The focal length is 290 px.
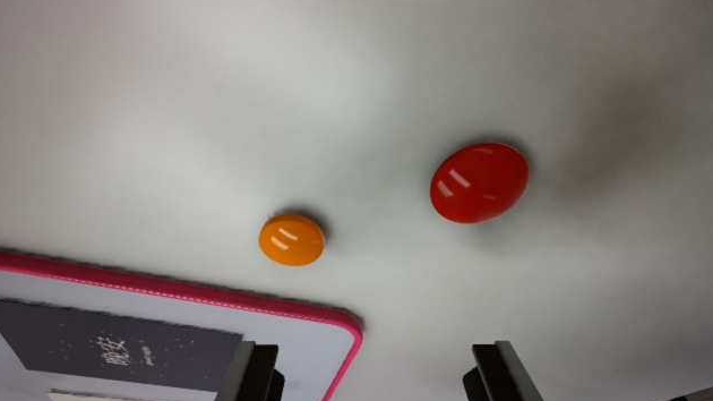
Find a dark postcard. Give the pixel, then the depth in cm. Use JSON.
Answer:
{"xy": [57, 352], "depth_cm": 19.4}

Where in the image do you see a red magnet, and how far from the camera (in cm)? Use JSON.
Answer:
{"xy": [480, 189], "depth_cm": 11.3}

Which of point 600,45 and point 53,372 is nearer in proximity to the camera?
point 600,45

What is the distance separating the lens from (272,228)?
128mm

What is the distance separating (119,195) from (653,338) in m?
0.325

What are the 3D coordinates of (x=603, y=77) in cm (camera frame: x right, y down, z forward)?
(8.3, -4.1, 9.8)

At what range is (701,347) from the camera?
0.203 meters

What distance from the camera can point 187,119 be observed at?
107 mm

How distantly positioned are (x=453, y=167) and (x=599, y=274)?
11.7 cm

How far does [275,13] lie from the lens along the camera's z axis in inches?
3.46

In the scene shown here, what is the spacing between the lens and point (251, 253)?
0.490 ft

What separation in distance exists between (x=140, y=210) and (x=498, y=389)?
0.510ft

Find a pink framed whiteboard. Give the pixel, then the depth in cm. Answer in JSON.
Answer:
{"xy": [303, 360], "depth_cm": 20.2}

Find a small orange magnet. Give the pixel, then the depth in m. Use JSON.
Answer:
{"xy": [295, 230], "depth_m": 0.127}

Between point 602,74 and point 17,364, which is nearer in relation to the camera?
point 602,74

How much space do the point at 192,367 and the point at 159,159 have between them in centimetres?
16.5

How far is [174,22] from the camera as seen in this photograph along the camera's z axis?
8.9 centimetres

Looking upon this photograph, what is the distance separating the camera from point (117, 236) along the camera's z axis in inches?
5.62

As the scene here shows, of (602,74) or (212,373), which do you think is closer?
(602,74)

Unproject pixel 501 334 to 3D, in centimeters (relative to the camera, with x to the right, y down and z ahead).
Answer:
(9.7, 9.0, 19.4)

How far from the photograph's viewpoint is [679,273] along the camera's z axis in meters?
0.157
